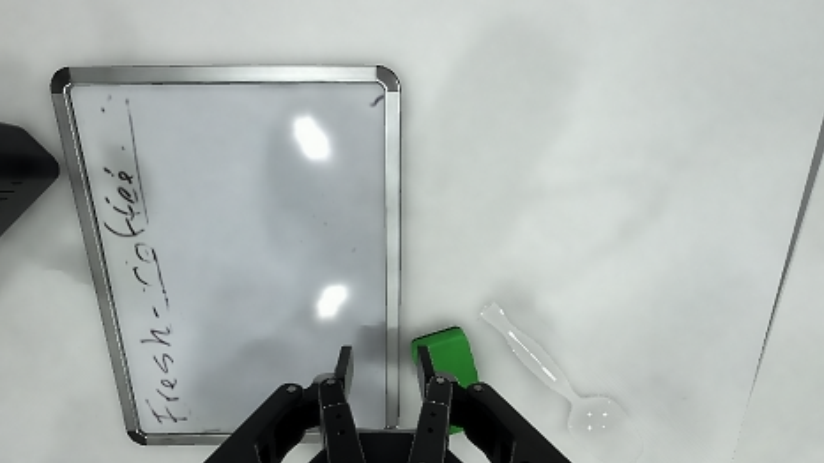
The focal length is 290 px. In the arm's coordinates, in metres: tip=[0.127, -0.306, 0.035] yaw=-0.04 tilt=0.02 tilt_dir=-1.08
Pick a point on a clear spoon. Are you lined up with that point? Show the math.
Clear spoon: pixel (602, 440)
Where the gripper would land: (384, 311)
Offset right in the picture ~ 0.229 m
Offset up in the picture ~ -0.144 m
Picture right, in the arm's axes = (cos(yaw), sin(yaw)) = (cos(-0.04), sin(-0.04)) = (0.999, -0.040)
Picture up, in the arm's axes = (-sin(yaw), cos(yaw)) = (0.040, 0.999)
Move = offset right * picture right + offset up * picture up = 0.229 * (0.999, -0.040) + (-0.144) * (0.040, 0.999) = (0.223, -0.153) m
Goal = tip + move = (0.127, -0.306) + (0.223, -0.153) = (0.350, -0.459) m
Length of the move = sqrt(0.223**2 + (-0.153)**2) = 0.270 m
Lined up (within 0.02 m)? 0.270 >= 0.02, so no
